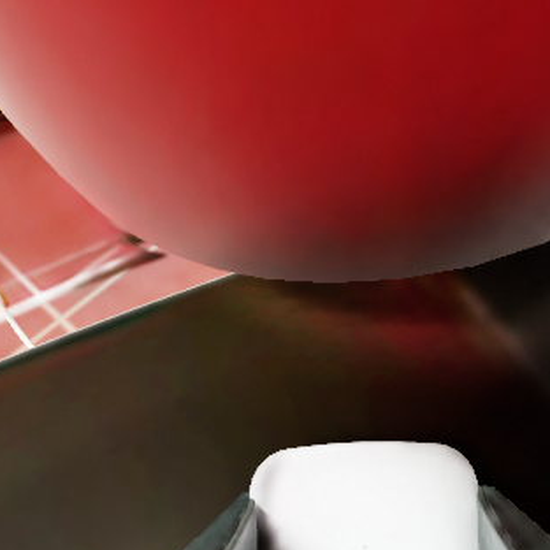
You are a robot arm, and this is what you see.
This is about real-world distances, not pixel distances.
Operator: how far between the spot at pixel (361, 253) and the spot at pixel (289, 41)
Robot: 30 millimetres.
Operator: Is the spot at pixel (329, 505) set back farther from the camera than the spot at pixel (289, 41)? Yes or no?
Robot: Yes.
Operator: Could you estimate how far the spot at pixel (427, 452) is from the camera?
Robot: 86 millimetres.
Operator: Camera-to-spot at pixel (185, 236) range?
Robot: 84 millimetres.
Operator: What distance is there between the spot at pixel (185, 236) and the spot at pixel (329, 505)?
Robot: 54 millimetres.
